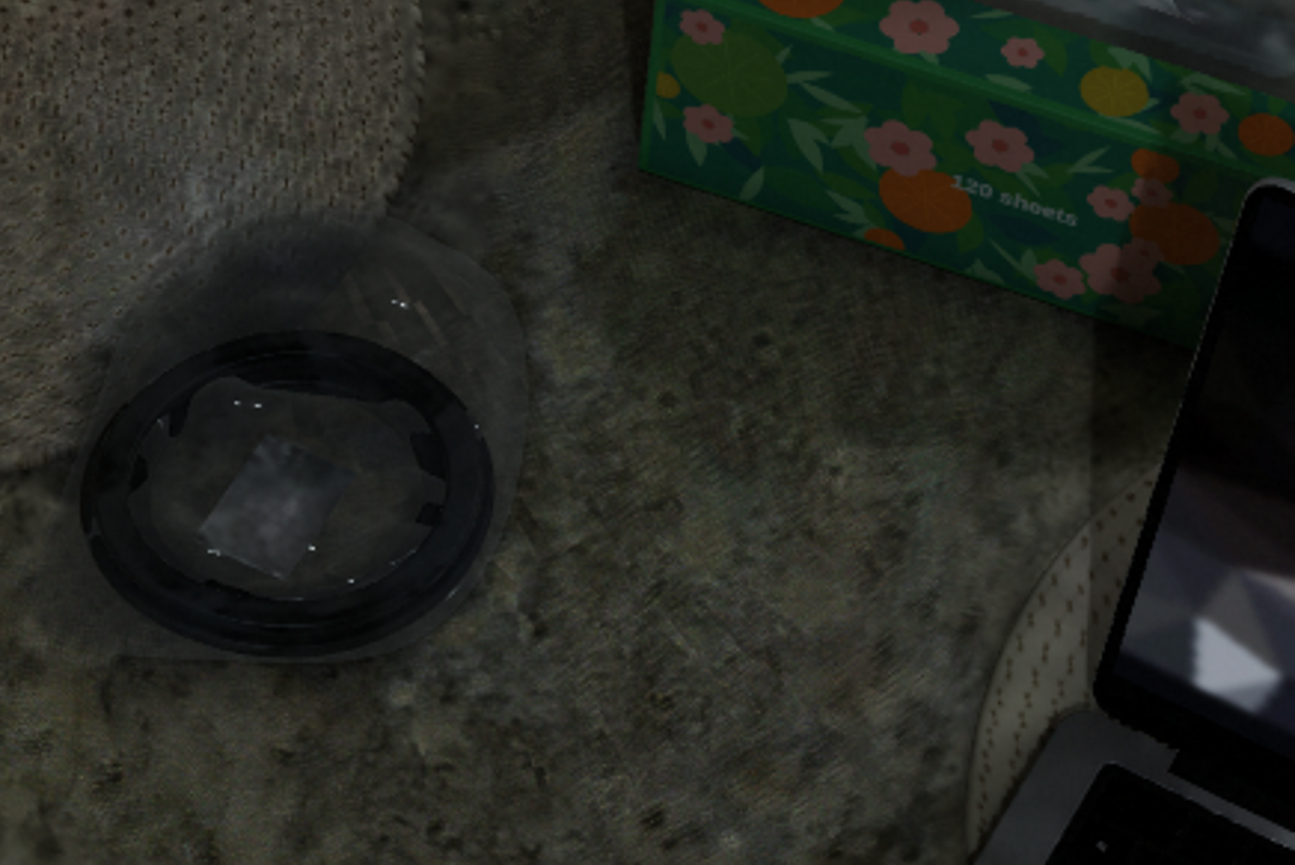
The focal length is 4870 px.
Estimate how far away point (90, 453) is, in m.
1.523
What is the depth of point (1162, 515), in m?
1.431
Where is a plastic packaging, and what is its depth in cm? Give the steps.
Location: (357, 361)
Endpoints: (104, 384), (501, 530)
Size in pixels = sqrt((501 - 104)^2 + (530 - 384)^2) = 423 px
Actual size ≈ 13.8 cm
Distance from the camera = focal length * actual size / size in pixels = 4870 * 13.8 / 423 = 158.9 cm
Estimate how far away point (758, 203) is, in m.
1.615
